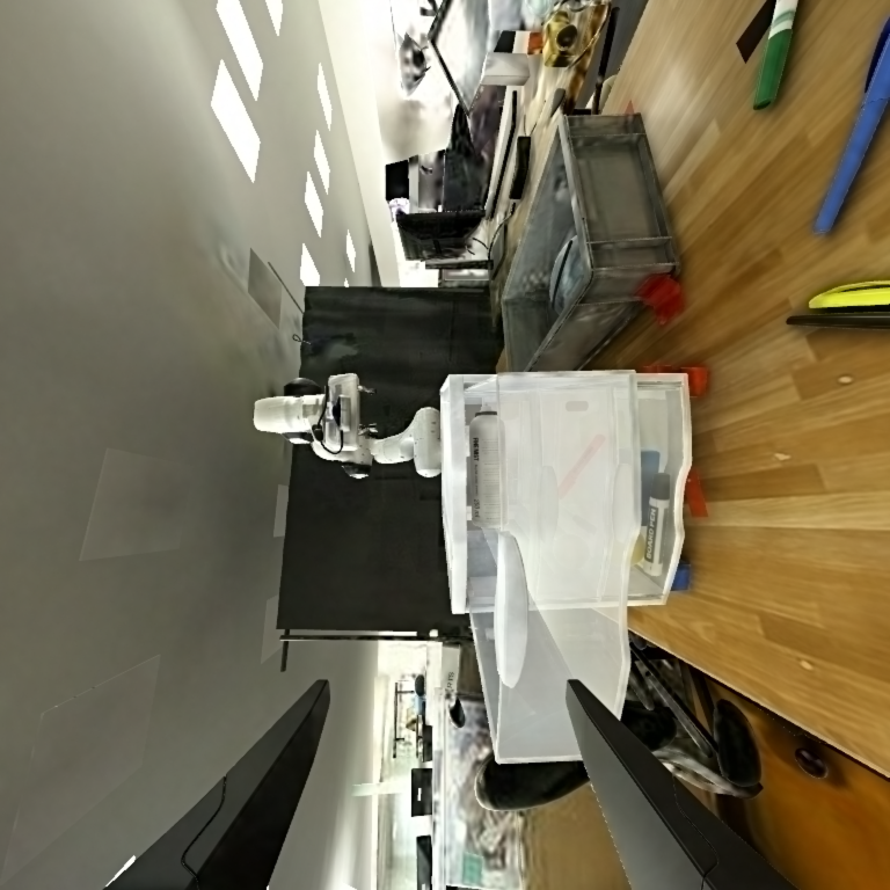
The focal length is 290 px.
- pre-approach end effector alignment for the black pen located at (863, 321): Right: 0.30 m, then up: 0.16 m
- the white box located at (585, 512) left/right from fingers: Right: 0.07 m
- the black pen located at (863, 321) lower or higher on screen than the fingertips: Higher
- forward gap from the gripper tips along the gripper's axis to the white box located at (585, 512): 0.05 m
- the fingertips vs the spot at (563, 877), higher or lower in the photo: Higher
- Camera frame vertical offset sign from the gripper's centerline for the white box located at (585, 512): Up
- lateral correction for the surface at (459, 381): Right
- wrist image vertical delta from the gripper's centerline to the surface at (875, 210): Up: 0.24 m
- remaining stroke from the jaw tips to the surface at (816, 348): 0.16 m
